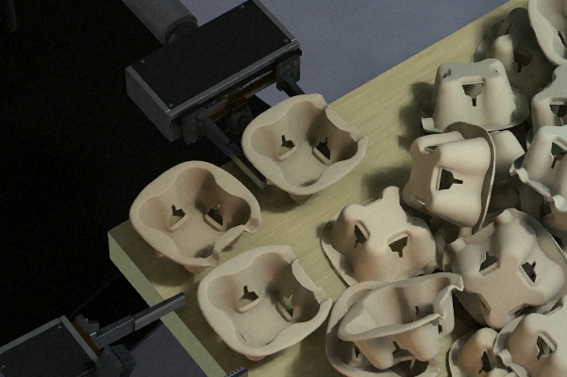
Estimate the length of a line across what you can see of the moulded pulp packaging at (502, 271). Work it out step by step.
Actual size ≈ 10.9 cm
Endpoints: (457, 298), (555, 240)
Size in the image = √((555 - 457)² + (298 - 240)²) = 114 px
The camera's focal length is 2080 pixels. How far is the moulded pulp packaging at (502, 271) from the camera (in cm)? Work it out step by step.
Depth = focal length × actual size / size in the image = 2080 × 10.9 / 114 = 198.9 cm
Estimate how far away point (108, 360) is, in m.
1.798
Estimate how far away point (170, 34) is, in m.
2.122
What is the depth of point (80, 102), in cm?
260.4
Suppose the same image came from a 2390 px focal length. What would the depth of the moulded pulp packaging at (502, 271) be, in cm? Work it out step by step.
Depth = focal length × actual size / size in the image = 2390 × 10.9 / 114 = 228.5 cm
